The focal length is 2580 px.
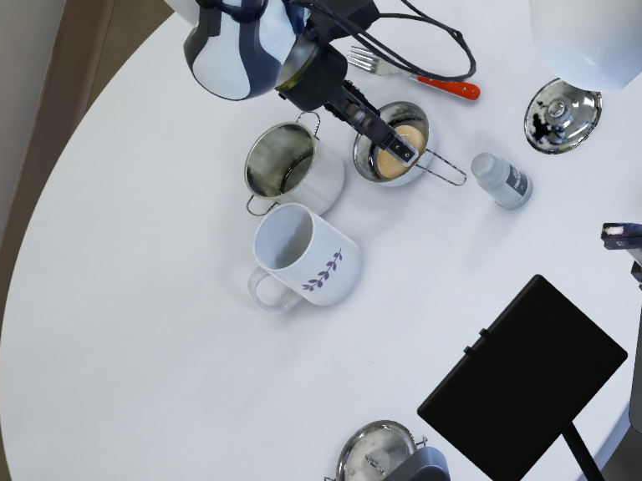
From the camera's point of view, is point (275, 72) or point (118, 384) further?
point (118, 384)

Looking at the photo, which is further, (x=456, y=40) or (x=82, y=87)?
(x=82, y=87)

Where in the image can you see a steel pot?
(270, 161)

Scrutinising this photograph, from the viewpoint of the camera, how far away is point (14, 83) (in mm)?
4161

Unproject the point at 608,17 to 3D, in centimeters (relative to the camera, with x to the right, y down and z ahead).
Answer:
(23.2, -17.9, 207.7)

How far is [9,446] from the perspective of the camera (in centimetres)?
302.2

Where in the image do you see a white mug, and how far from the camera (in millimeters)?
[290,230], 2837 millimeters

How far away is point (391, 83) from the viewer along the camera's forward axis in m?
2.92

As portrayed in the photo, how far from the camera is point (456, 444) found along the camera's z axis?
1.96 metres

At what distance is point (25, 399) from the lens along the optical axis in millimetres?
3039

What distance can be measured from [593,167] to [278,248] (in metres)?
0.37

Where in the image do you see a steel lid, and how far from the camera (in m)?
(563, 117), 2.748 m

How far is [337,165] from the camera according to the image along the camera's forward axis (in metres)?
2.89

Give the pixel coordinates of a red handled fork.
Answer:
[465,91]

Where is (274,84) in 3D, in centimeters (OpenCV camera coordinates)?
(-4.7, -15.7, 259.6)

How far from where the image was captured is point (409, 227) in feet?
9.25

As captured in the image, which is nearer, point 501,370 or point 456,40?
point 501,370

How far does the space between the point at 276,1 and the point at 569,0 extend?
557 millimetres

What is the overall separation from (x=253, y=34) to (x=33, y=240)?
2.329 feet

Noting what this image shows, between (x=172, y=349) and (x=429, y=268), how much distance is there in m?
0.34

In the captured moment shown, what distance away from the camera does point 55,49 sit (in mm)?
4239
